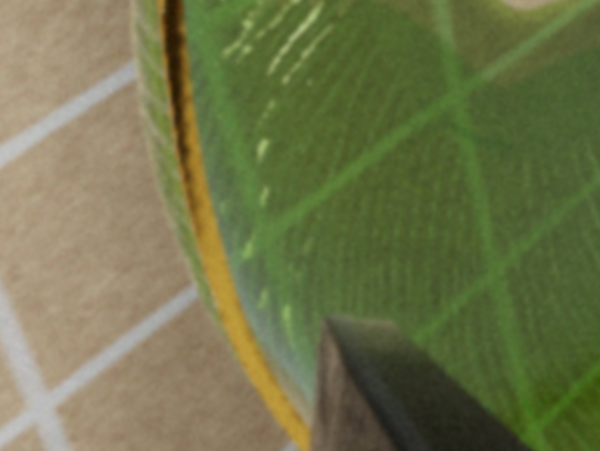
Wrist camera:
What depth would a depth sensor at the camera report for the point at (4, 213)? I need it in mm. 197
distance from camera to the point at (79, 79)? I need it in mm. 199
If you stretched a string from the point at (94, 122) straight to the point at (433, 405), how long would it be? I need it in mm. 109
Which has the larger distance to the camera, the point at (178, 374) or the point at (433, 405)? point at (178, 374)
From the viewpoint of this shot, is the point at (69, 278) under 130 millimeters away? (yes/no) No.
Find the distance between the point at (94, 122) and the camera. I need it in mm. 204
